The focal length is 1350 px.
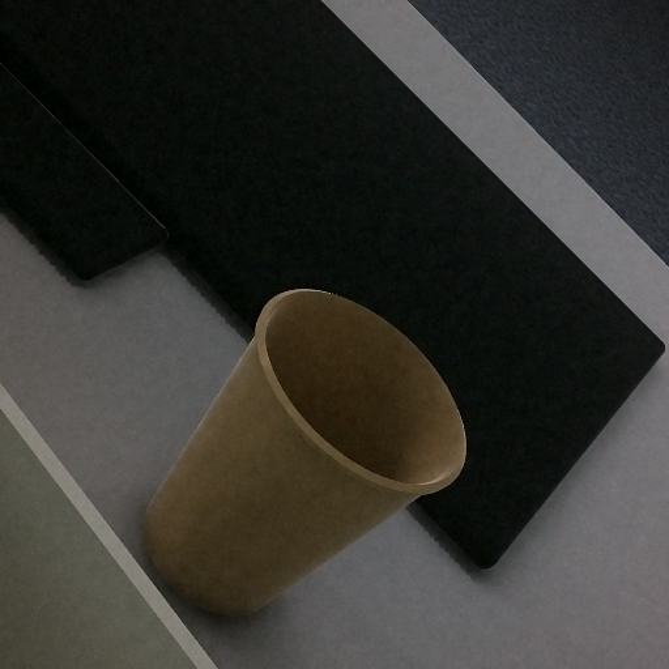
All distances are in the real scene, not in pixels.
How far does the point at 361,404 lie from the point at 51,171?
0.555 feet

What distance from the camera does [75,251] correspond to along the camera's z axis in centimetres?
50.8

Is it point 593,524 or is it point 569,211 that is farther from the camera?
point 569,211

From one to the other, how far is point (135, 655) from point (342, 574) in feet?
0.509

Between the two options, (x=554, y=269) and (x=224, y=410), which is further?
(x=554, y=269)

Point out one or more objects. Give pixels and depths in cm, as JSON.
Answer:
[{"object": "small black slab", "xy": [96, 212], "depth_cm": 53.2}, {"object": "paper cup", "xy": [284, 476], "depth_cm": 39.1}]

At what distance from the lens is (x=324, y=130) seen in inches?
27.07

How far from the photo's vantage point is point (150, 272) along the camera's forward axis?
542 millimetres

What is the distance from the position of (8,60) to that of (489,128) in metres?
0.372

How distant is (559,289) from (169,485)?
35.0cm

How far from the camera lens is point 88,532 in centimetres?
34.6

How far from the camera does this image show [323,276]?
59.3 cm

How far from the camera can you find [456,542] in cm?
53.8

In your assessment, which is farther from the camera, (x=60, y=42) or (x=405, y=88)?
(x=405, y=88)

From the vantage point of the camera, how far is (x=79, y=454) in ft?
1.480

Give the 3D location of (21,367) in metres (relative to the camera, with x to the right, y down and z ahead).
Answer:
(-0.107, 0.011, 0.462)

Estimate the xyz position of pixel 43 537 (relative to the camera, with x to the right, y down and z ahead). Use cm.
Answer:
(-7.6, 5.3, 35.4)

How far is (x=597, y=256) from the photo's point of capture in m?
0.822
